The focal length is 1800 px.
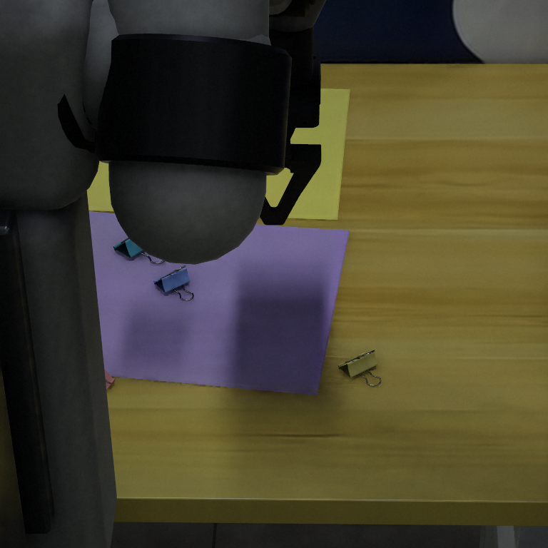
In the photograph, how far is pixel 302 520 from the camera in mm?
1291

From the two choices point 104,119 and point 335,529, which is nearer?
point 104,119

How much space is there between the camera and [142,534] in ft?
7.470

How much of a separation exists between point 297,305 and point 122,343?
0.479ft

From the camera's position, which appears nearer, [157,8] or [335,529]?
[157,8]

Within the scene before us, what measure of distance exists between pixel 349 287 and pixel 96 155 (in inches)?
23.33

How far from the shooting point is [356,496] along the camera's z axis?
128.0cm

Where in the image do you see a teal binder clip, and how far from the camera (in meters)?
[125, 245], 1.514 meters

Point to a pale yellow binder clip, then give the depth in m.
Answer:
[348,367], 1.376 m

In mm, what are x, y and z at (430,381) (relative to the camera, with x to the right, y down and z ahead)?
(120, 82, 1378)

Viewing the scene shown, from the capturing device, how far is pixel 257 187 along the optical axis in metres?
0.895

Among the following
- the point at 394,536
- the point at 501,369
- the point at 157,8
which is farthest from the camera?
the point at 394,536

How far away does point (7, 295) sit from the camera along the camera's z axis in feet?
3.050

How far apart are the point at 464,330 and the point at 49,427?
0.502 m

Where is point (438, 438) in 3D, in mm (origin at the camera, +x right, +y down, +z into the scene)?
(121, 121, 1327)

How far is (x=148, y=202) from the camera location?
0.878m

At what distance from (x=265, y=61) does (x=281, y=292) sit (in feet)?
1.965

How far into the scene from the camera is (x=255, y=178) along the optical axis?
0.893 m

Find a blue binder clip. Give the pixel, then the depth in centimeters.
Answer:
(175, 279), 146.6 centimeters

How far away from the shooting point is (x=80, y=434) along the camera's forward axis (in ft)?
3.350
